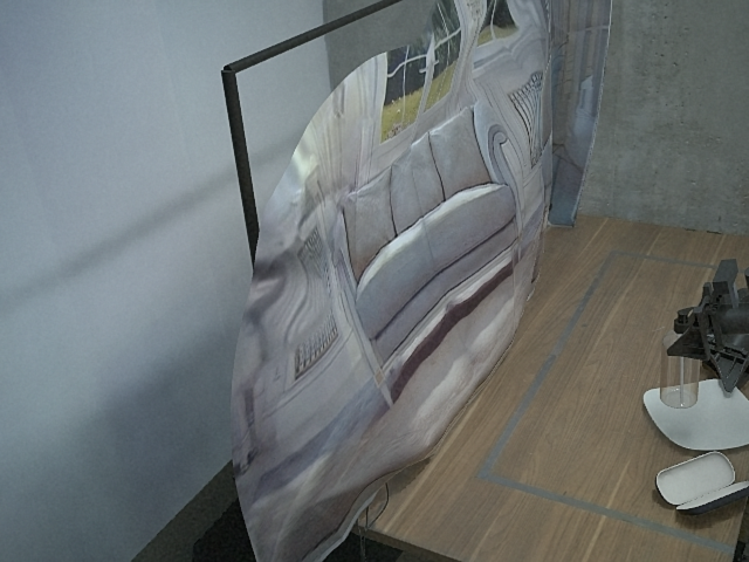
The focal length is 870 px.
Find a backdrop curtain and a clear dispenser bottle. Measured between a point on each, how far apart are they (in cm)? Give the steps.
Backdrop curtain: at (400, 199), depth: about 164.9 cm
Clear dispenser bottle: at (674, 391), depth: about 163.6 cm
Difference in the image plane: about 63.2 cm
Depth difference = 164.9 - 163.6 = 1.3 cm
Distance = sqrt(difference in the image plane^2 + depth difference^2) = sqrt(63.2^2 + 1.3^2) = 63.2 cm
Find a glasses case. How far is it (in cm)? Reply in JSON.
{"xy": [703, 494], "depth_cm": 158.2}
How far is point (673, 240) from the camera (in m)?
2.516
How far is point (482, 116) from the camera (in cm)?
189.9
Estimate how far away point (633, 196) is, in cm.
262.8
